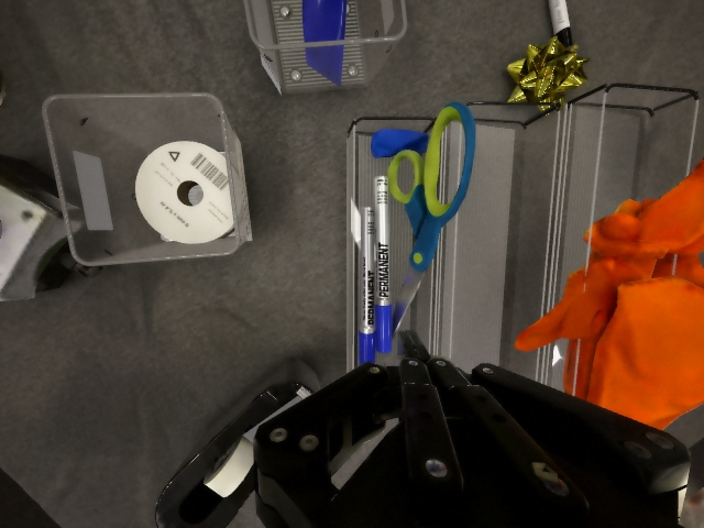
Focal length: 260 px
the clear bin at (89,193) observed depth (mm): 173
depth of the gold bow at (532,79) (mm): 241
3D dist the white ribbon spool at (187,165) to the gold bow at (532,79) (mm): 316
front-most of point (105,432), the white ribbon spool at (187,165): white ribbon spool at (187,165)
